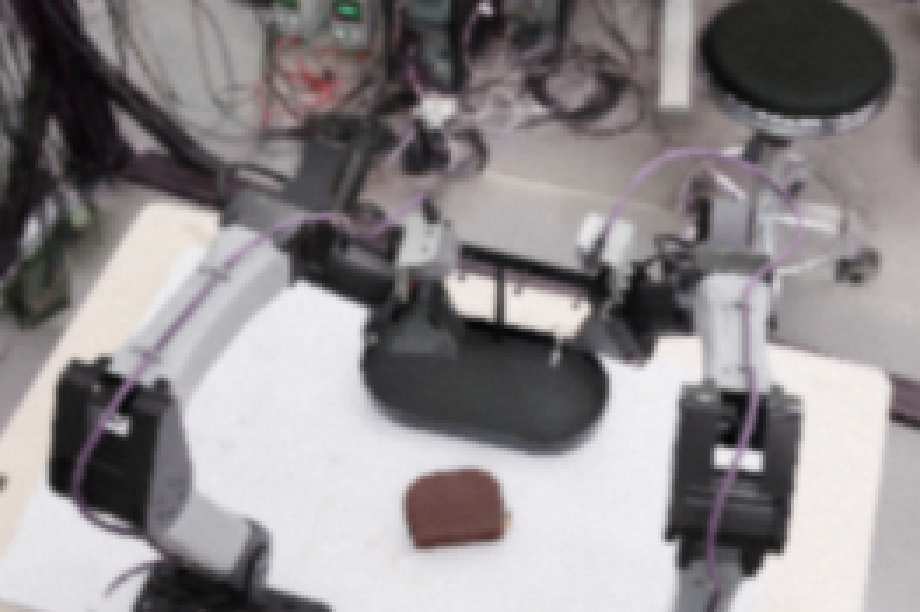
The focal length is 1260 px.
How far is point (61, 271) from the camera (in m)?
2.366
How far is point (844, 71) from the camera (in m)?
2.015
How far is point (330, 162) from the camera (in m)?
1.134
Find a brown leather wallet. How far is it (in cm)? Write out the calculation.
Pixel: (460, 515)
Endpoints: (402, 513), (503, 502)
Span in pixels = √((503 - 402)² + (513 - 502)²) = 102 px
Real span ≈ 11.1 cm
Distance = focal length · real span / span in pixels = 1260 · 11.1 / 102 = 137.1 cm
